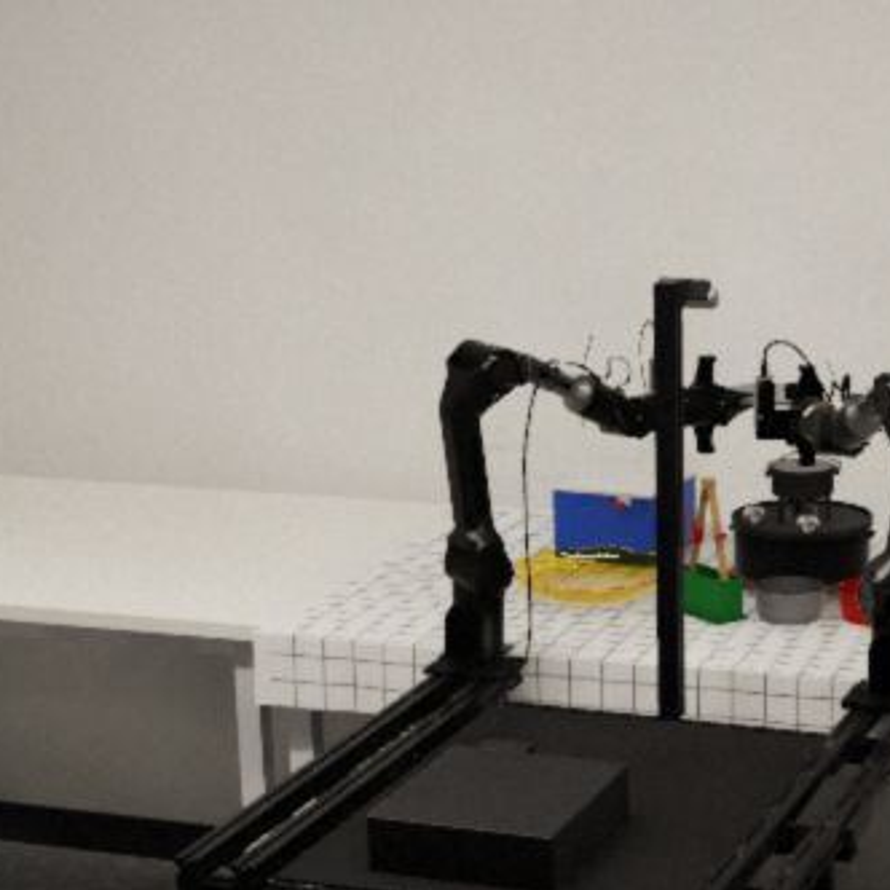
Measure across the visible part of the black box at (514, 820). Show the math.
Actual size ≈ 28.4 cm
Edge pixels: (378, 805), (613, 832)
Size in pixels = √((613 − 378)² + (832 − 805)²) = 237 px
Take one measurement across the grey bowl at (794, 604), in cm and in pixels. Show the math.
Actual size ≈ 9.7 cm
Edge pixels: (756, 600), (822, 600)
Size in pixels = 822 − 756 = 66 px
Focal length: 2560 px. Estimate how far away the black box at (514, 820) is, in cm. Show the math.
Distance from the camera = focal length × actual size ÷ size in pixels = 2560 × 28.4 ÷ 237 = 306.8 cm
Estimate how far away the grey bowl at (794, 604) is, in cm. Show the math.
Distance from the camera = focal length × actual size ÷ size in pixels = 2560 × 9.7 ÷ 66 = 376.2 cm
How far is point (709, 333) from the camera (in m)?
4.294
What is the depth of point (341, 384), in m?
4.541
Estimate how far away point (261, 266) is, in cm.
452.7
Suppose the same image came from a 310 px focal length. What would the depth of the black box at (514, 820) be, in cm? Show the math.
Distance from the camera = focal length × actual size ÷ size in pixels = 310 × 28.4 ÷ 237 = 37.1 cm
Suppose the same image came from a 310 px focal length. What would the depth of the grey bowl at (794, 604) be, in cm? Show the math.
Distance from the camera = focal length × actual size ÷ size in pixels = 310 × 9.7 ÷ 66 = 45.6 cm
